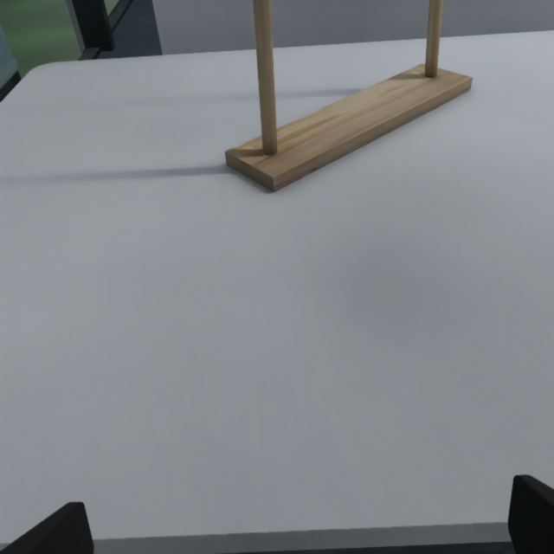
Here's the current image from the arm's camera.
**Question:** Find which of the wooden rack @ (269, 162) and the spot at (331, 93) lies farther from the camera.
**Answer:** The spot at (331, 93) is the more distant one.

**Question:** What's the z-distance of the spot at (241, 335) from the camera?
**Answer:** Somewhere near 37.9 cm.

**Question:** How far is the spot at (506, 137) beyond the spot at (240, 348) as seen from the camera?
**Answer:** Estimated 21.0 cm.

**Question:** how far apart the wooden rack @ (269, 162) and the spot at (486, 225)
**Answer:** They're about 21.6 cm apart.

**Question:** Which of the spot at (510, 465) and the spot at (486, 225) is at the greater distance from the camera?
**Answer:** It would be the spot at (486, 225).

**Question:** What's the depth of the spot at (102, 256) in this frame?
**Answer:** Roughly 45.8 cm.

